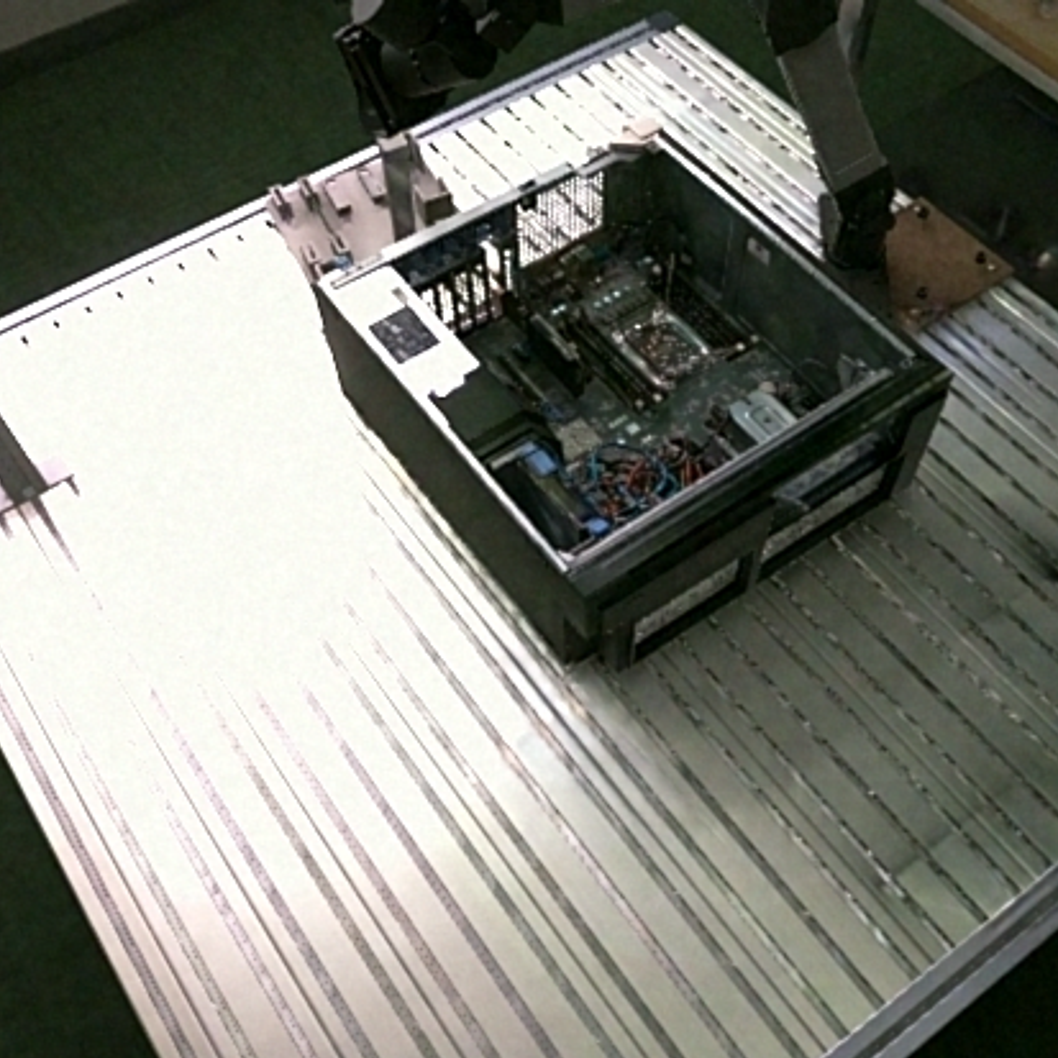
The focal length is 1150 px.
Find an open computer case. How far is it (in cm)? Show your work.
Pixel: (774, 352)
Edges: (494, 195), (792, 563)
Span in the image = √((792 − 494)² + (563 − 195)²) = 474 px
Physical span ≈ 49.3 cm
Depth = focal length × physical span / span in the image = 1150 × 49.3 / 474 = 119.6 cm
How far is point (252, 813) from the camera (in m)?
1.036
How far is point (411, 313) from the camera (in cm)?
110.9
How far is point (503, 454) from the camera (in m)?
1.042
